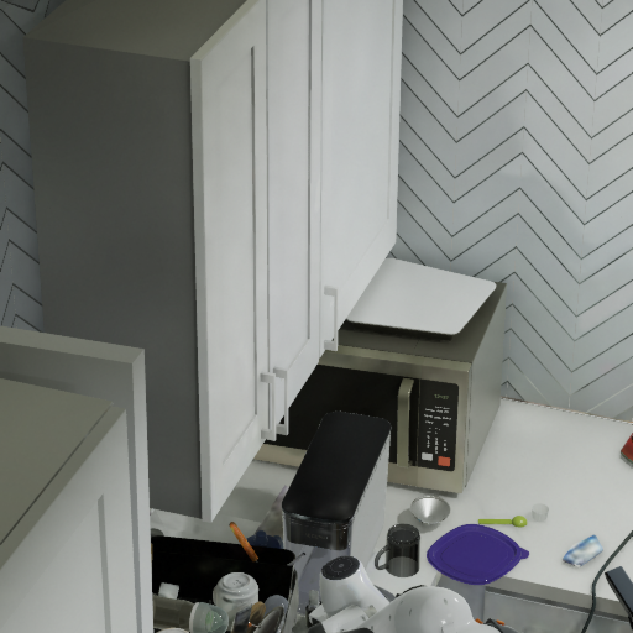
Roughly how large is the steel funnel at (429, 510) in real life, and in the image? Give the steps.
Actual size ≈ 8.6 cm
Endpoints: (410, 510), (449, 510)
Size in pixels = 449 - 410 = 39 px
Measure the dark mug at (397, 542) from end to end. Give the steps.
Actual size ≈ 10.8 cm
Endpoints: (397, 524), (397, 577)
Size in pixels = 577 - 524 = 53 px
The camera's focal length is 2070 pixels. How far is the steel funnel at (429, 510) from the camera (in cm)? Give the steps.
Distance from the camera = focal length * actual size / size in pixels = 2070 * 8.6 / 39 = 456.5 cm
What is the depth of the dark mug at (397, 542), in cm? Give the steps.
Distance from the camera = focal length * actual size / size in pixels = 2070 * 10.8 / 53 = 421.8 cm
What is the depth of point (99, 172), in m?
3.501
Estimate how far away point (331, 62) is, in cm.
398.0
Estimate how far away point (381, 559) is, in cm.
429.5
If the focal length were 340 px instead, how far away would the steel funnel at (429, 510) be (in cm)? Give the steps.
Distance from the camera = focal length * actual size / size in pixels = 340 * 8.6 / 39 = 75.0 cm
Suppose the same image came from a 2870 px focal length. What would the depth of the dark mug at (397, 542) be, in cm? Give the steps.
Distance from the camera = focal length * actual size / size in pixels = 2870 * 10.8 / 53 = 584.8 cm
